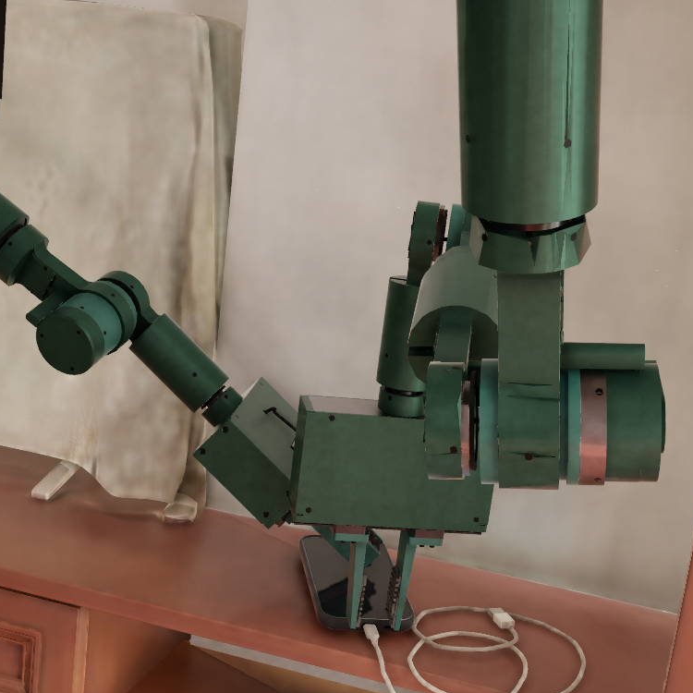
For this image, determine the depth of the white charging cable at [422, 613].
1.051 metres
Estimate the distance between the camera and the surface at [124, 397].
1.201 metres
Is the gap between the camera and the surface at [127, 84] smaller than 0.7 metres? Return a boolean.
false
